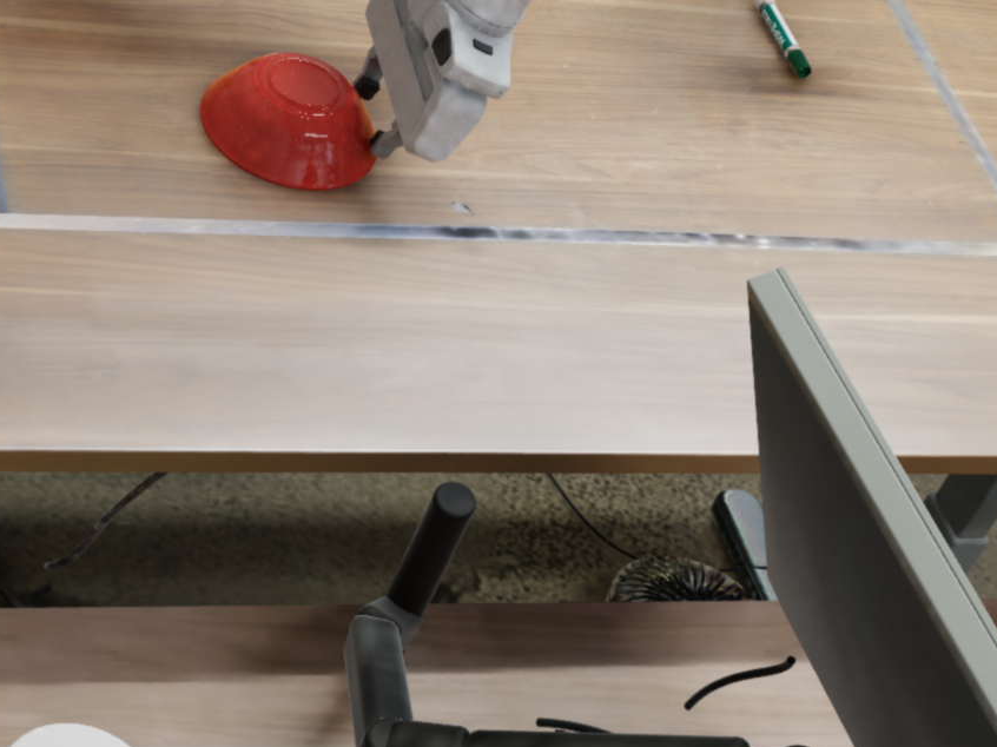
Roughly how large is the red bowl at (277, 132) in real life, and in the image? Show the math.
True size ≈ 13.4 cm
Opposite edges: (227, 159), (358, 93)
Size in pixels = √((358 - 227)² + (159 - 93)²) = 147 px
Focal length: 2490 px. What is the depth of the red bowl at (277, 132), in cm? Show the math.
Distance from the camera = focal length · true size / size in pixels = 2490 · 13.4 / 147 = 227.0 cm
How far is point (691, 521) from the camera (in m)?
3.352
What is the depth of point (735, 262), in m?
2.283
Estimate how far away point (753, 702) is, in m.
2.138
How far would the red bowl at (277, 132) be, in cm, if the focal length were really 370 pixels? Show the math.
Distance from the camera = focal length · true size / size in pixels = 370 · 13.4 / 147 = 33.7 cm
